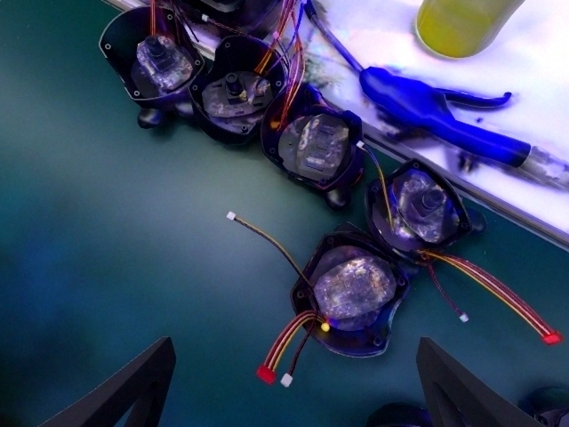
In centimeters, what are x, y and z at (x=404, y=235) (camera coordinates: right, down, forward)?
(10.3, 1.9, 24.0)

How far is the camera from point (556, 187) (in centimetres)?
24.8

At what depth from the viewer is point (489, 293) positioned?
0.241 m

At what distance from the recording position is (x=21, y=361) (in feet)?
0.834

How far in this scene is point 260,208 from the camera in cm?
27.3

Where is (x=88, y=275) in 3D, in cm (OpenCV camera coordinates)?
(-17.4, 5.5, 26.8)

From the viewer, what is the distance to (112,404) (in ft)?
0.273

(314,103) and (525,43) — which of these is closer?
(314,103)

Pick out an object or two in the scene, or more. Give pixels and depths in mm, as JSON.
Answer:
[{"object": "dark housing", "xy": [380, 192], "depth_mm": 250}, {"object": "silvery disc", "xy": [355, 279], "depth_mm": 223}, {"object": "blue air gun", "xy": [429, 104], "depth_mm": 252}]

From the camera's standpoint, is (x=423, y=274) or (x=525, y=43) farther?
(x=525, y=43)

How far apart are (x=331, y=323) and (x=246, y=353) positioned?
0.077 metres

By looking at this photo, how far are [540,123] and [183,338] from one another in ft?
1.273

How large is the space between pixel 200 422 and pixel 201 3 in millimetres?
370

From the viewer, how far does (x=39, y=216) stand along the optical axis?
28.5 cm

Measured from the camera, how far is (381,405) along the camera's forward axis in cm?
22.7

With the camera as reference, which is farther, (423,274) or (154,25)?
(154,25)

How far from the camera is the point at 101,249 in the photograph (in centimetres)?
27.3

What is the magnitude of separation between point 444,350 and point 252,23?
300 millimetres
